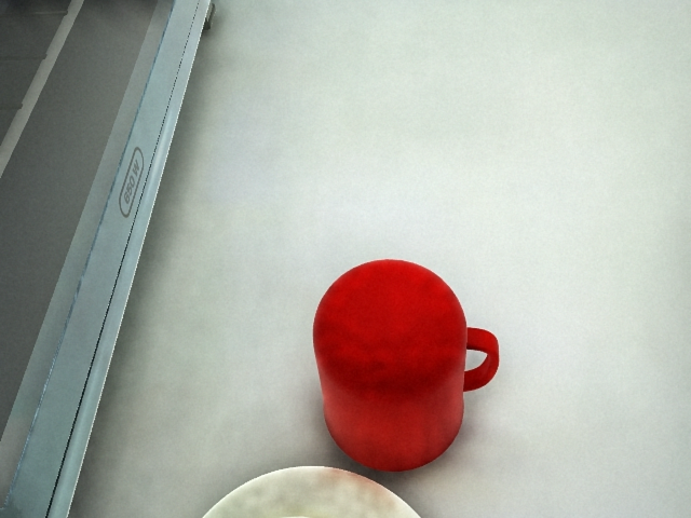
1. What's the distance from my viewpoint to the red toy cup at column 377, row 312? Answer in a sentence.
The distance from the camera to the red toy cup at column 377, row 312 is 16.5 centimetres.
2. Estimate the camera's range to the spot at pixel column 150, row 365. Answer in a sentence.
From the viewpoint of this photo, the spot at pixel column 150, row 365 is 22.8 centimetres away.
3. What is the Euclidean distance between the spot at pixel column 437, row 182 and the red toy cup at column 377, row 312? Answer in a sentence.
In the real scene, the spot at pixel column 437, row 182 and the red toy cup at column 377, row 312 are separated by 11.6 centimetres, point to point.
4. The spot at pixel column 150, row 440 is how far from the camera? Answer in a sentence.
The z-distance from the camera to the spot at pixel column 150, row 440 is 21.2 centimetres.
